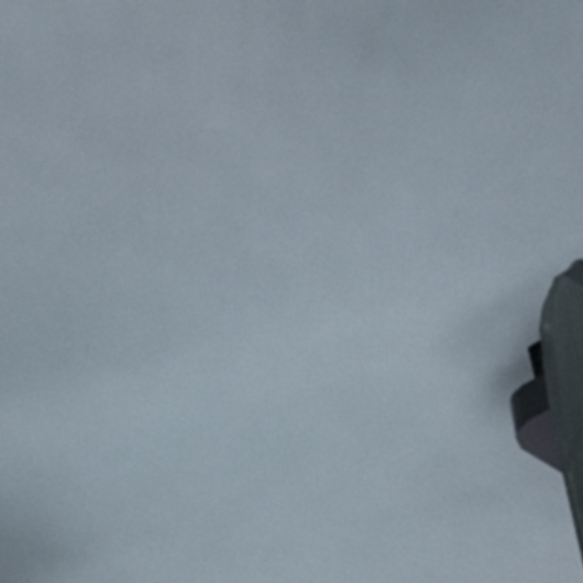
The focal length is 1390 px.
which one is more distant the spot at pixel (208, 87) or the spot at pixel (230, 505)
the spot at pixel (230, 505)
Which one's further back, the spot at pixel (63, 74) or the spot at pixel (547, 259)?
the spot at pixel (547, 259)
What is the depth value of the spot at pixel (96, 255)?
305mm
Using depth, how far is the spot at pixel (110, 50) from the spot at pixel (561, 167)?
100mm
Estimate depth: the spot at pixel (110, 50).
261mm
